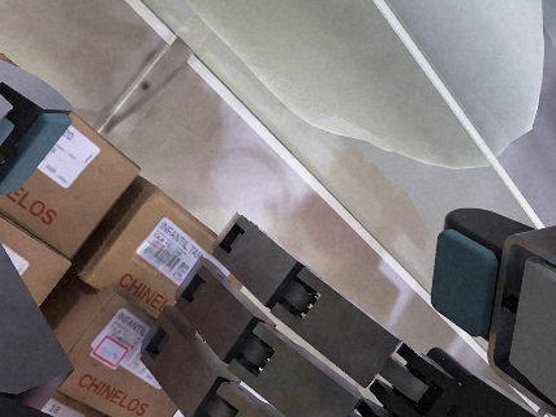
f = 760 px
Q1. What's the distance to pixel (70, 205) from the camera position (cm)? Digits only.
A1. 39.7

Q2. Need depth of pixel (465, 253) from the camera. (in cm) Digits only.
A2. 17.5

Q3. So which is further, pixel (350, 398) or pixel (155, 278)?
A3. pixel (155, 278)

